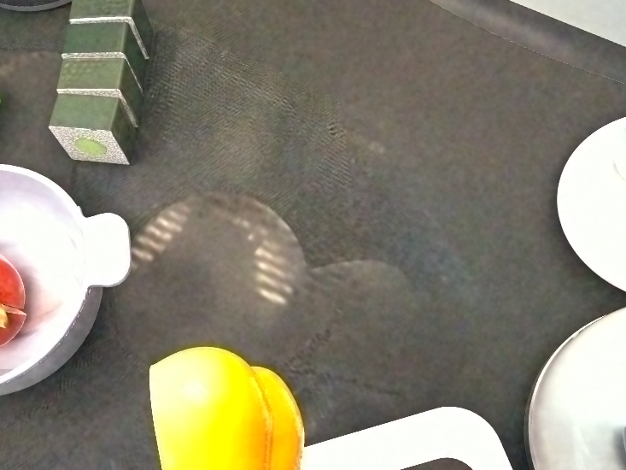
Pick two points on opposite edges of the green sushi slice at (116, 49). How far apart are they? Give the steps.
True size: about 5.0 cm
Endpoints: (65, 27), (145, 61)
Size in the image = sqrt((145 - 65)^2 + (61 - 27)^2) = 87 px
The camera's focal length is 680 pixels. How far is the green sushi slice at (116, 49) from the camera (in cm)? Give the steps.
Depth = focal length * true size / size in the image = 680 * 5.0 / 87 = 39.1 cm
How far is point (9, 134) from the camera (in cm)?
41.4
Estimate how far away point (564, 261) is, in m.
0.34
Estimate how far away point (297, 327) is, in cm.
34.7
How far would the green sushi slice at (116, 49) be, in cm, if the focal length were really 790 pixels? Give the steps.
Depth = focal length * true size / size in the image = 790 * 5.0 / 87 = 45.4 cm
